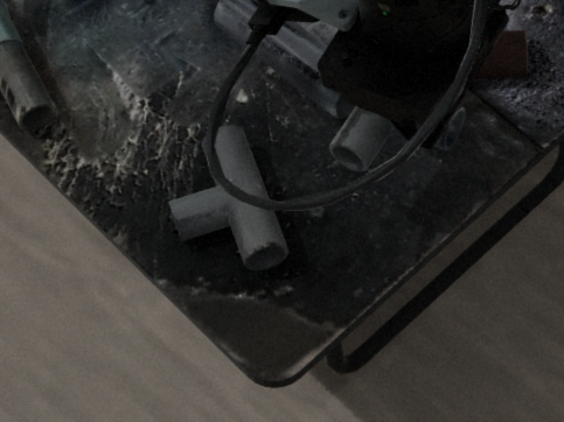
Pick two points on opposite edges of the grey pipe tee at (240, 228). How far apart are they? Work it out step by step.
Real size ≈ 7.4 cm
Edges: (174, 200), (288, 248)
Apparent size = √((288 − 174)² + (248 − 200)²) = 124 px
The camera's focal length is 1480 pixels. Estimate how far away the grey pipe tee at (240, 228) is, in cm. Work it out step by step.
Distance = focal length × real size / apparent size = 1480 × 7.4 / 124 = 88.3 cm
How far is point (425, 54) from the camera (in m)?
0.731
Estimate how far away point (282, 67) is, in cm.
91.1
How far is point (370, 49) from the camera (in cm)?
74.3
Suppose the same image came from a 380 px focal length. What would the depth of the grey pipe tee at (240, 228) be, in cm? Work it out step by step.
Distance = focal length × real size / apparent size = 380 × 7.4 / 124 = 22.7 cm
